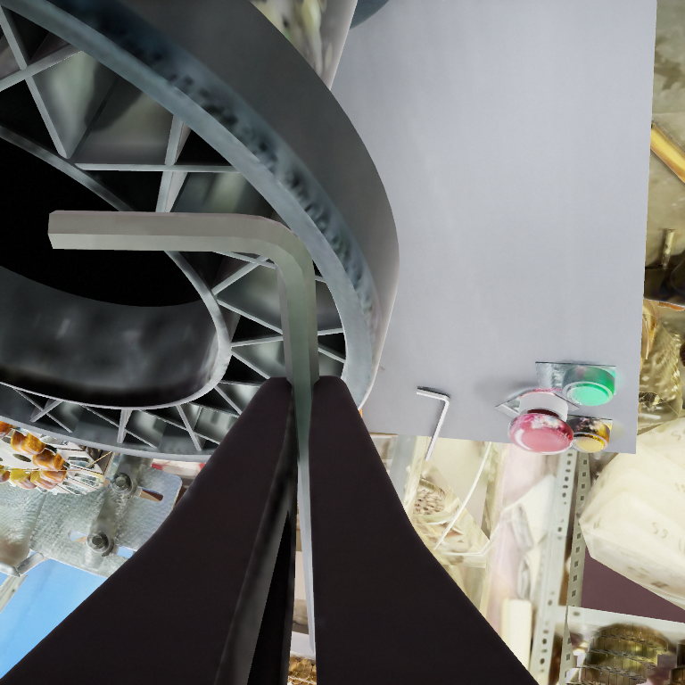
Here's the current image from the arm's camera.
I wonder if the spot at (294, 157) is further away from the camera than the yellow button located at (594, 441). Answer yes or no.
no

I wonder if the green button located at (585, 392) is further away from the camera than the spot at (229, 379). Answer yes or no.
yes

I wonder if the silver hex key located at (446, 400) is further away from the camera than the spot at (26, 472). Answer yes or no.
yes

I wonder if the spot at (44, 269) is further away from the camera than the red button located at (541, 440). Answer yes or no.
no

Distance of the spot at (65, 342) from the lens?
Looks like 8.2 in.

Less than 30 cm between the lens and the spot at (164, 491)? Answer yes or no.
no

